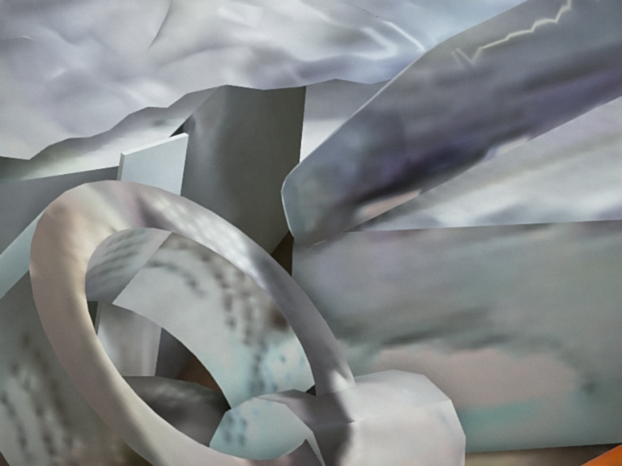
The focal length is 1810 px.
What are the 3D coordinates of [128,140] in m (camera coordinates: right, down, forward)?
(-0.047, -0.024, 0.470)

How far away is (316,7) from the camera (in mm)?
505

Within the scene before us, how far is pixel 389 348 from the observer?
0.466 m

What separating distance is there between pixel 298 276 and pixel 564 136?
96 millimetres

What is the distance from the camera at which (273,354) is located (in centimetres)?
43.5

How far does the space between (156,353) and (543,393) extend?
0.103m

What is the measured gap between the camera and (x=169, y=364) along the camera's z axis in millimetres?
506

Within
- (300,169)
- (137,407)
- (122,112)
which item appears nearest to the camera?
(137,407)

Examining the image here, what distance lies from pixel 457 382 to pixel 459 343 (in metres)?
0.012

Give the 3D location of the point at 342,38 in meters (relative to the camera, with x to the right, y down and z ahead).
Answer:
(0.009, -0.054, 0.502)

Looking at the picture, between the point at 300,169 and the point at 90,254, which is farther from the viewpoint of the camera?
the point at 300,169

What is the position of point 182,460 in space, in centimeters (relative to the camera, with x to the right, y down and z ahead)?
(-2.7, 4.7, 37.5)

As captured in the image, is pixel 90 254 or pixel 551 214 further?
pixel 551 214

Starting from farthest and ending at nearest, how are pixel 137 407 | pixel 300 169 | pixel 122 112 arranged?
pixel 122 112 → pixel 300 169 → pixel 137 407

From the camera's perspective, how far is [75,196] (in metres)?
0.410

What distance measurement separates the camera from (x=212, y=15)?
49.2 centimetres

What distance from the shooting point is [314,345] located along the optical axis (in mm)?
434

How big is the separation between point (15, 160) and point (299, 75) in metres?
0.083

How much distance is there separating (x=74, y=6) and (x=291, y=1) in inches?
2.38

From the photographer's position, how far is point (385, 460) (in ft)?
1.378

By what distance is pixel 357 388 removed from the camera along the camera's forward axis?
0.431 metres

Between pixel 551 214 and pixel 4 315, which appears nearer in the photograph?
pixel 4 315

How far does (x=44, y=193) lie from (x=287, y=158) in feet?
0.454
